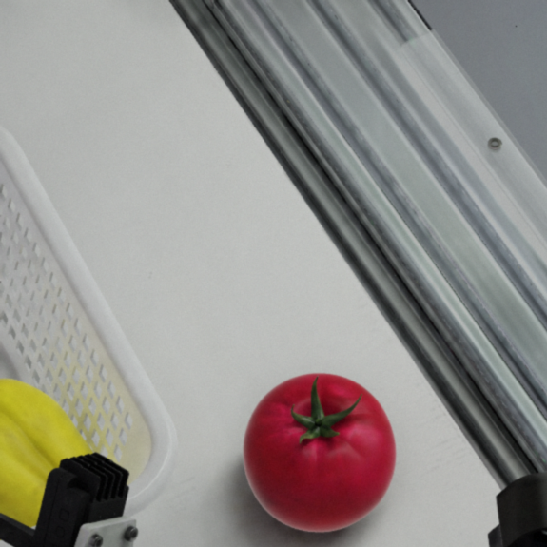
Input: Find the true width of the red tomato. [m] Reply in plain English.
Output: Maybe 0.08 metres.
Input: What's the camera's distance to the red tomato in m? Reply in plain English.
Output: I'd estimate 2.02 metres.
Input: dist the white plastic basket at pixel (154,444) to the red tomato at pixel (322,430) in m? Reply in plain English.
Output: They're about 0.10 metres apart.
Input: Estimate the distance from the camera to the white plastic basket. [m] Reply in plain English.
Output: Its depth is about 1.96 metres.
